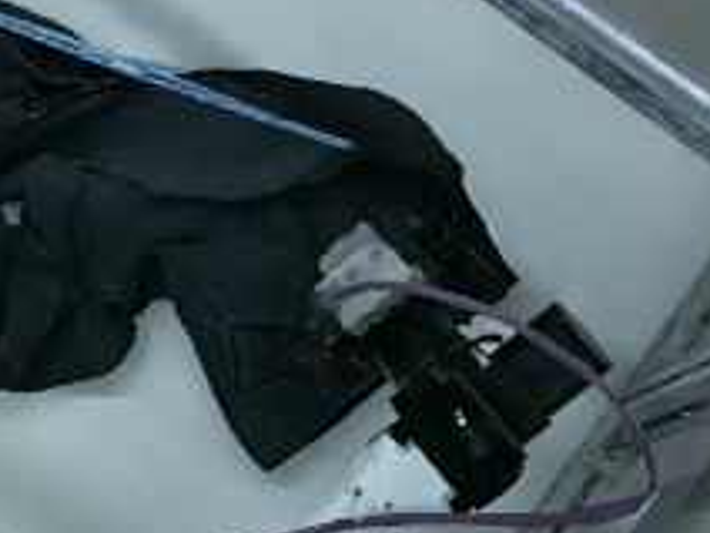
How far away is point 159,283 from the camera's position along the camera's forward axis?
4.055 feet

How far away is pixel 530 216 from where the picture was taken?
4.381ft

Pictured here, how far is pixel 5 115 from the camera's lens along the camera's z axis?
1.192 m

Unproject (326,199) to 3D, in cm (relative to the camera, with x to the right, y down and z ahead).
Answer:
(-2.9, -6.3, 129.8)

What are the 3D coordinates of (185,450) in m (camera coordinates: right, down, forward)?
(-0.153, 0.166, 1.216)

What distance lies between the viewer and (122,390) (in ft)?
4.002

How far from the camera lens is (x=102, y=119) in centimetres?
126.7

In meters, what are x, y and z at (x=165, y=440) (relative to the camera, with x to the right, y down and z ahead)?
(-0.171, 0.157, 1.215)

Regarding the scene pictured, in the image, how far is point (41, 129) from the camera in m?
1.216

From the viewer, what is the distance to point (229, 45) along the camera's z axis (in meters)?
1.328

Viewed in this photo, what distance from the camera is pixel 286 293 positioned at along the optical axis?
48.09 inches

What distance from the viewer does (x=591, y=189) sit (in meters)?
1.354
